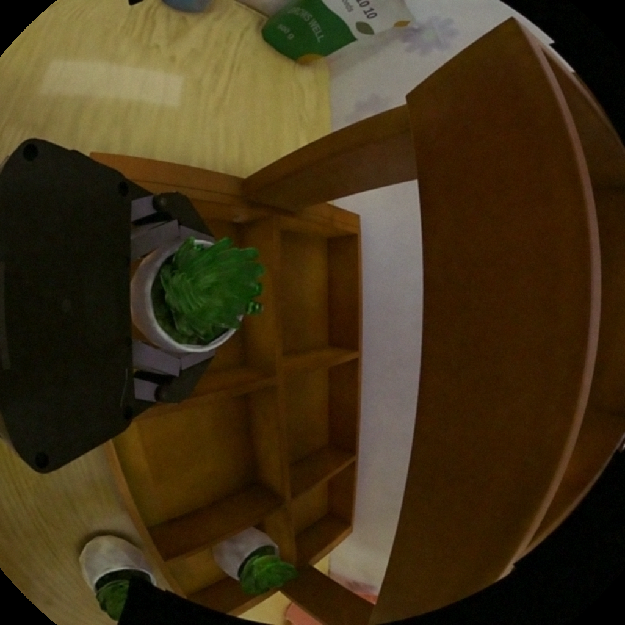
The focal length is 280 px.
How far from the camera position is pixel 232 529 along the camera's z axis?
0.18 meters

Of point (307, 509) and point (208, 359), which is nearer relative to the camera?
point (208, 359)

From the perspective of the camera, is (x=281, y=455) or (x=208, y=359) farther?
(x=281, y=455)

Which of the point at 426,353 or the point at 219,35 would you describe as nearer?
the point at 426,353

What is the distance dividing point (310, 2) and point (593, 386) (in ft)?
1.32

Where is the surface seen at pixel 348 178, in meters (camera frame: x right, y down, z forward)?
(0.021, -0.078, 0.148)

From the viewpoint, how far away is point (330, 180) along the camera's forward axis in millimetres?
152

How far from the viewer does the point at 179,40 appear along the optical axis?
0.502 ft

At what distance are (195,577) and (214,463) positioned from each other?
0.516 ft

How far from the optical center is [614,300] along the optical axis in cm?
8.4

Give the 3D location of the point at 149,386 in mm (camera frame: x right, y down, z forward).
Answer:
(-70, 32, 103)

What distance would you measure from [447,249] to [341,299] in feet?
0.79

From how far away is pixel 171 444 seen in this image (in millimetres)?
186

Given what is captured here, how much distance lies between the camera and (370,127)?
0.340ft

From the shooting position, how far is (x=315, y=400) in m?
0.31

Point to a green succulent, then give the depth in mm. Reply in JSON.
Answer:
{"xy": [197, 296], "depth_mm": 114}

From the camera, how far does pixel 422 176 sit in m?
0.07

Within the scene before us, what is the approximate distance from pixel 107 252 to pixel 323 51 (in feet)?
1.22
